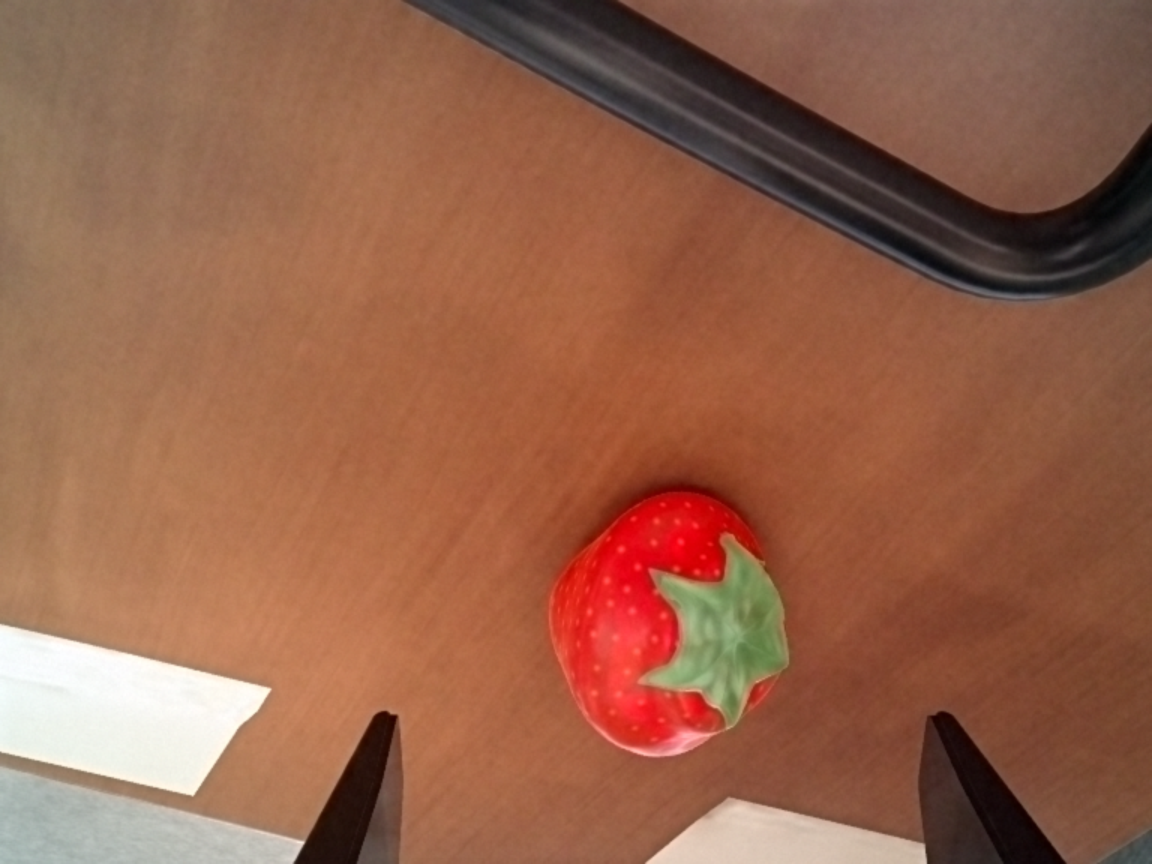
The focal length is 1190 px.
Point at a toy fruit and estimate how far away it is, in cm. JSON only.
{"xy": [647, 608], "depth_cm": 18.1}
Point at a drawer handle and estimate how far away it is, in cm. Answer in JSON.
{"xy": [620, 51], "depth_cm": 10.4}
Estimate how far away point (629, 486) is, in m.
0.203
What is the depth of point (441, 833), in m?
0.282
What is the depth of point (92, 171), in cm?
16.4
